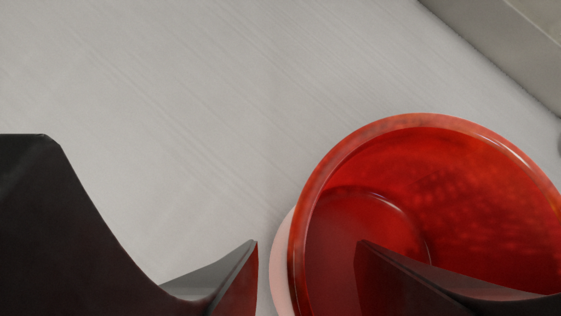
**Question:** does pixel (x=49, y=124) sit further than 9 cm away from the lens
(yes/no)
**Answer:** Yes.

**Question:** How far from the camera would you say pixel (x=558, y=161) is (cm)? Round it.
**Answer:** 23 cm.

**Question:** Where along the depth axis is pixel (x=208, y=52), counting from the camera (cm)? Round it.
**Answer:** 22 cm.

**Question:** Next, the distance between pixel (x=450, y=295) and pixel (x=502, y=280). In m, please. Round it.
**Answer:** 0.11 m.

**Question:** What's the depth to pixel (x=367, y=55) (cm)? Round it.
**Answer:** 23 cm.

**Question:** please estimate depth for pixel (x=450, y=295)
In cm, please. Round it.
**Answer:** 7 cm.

